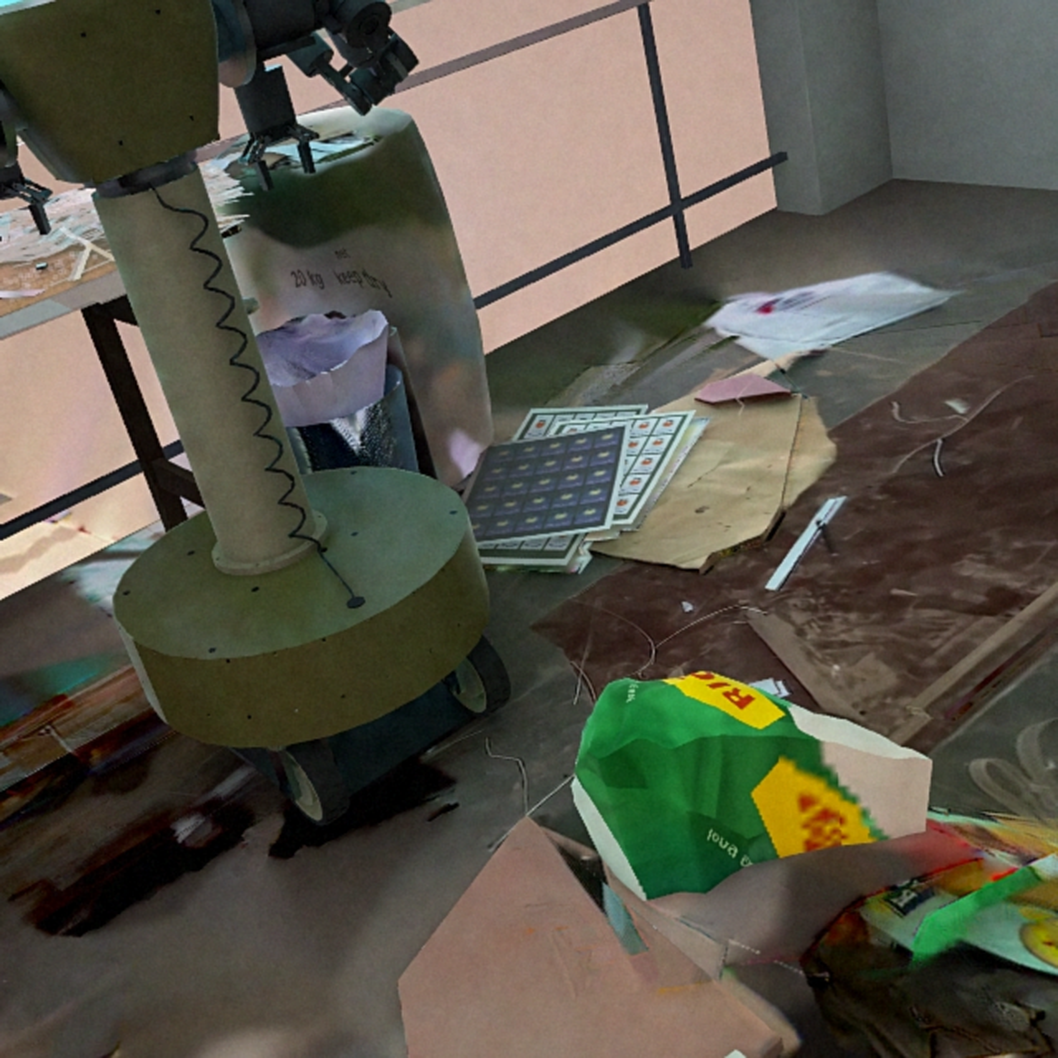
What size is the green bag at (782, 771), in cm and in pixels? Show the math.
Physical size ≈ 46.2 cm
Opposite edges: (573, 796), (925, 755)
Apparent size = √((925 - 573)² + (796 - 755)²) = 354 px
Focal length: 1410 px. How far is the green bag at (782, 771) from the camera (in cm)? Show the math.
Distance = focal length × physical size / apparent size = 1410 × 46.2 / 354 = 184.0 cm
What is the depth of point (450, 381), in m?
3.051
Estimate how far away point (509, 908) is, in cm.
190.4
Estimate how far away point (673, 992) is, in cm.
171.5
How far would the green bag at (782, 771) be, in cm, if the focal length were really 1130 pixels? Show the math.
Distance = focal length × physical size / apparent size = 1130 × 46.2 / 354 = 147.5 cm
